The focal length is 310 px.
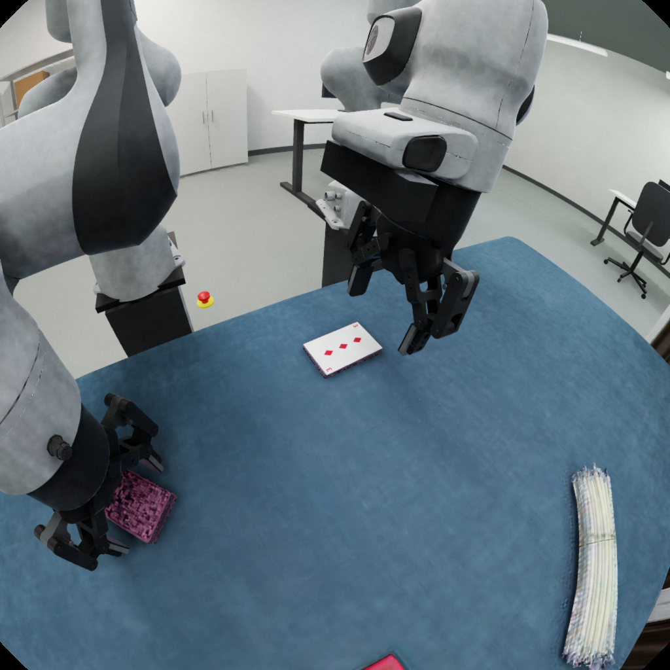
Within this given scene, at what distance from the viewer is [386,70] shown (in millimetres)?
187

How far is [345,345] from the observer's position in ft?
1.348

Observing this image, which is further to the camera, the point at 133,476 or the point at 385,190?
the point at 133,476

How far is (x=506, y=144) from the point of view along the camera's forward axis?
0.165m

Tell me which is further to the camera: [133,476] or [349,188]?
[133,476]

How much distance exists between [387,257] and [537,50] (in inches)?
8.51

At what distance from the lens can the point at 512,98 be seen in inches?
5.49

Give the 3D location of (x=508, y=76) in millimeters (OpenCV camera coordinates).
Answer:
(107, -160, 125)

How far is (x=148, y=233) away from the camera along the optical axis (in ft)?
0.492

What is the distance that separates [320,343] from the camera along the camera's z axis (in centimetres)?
41.0

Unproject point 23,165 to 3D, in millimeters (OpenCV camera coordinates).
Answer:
(-139, -76, 74)

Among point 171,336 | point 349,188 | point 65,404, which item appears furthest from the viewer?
point 171,336

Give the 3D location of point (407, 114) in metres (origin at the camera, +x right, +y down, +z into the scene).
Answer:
(0.048, -0.146, 0.168)

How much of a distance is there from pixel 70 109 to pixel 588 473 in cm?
54.2

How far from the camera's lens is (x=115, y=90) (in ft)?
0.279

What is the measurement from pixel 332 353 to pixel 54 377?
321 mm

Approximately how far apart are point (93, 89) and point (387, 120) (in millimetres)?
162

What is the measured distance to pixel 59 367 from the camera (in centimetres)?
11.7

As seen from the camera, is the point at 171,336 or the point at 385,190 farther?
the point at 171,336

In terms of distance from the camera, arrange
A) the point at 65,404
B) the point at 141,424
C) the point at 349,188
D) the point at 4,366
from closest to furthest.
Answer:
the point at 4,366
the point at 65,404
the point at 349,188
the point at 141,424

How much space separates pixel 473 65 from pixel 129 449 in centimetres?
36.9

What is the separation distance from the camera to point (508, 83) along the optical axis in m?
0.130

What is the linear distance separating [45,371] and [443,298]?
25.7 cm
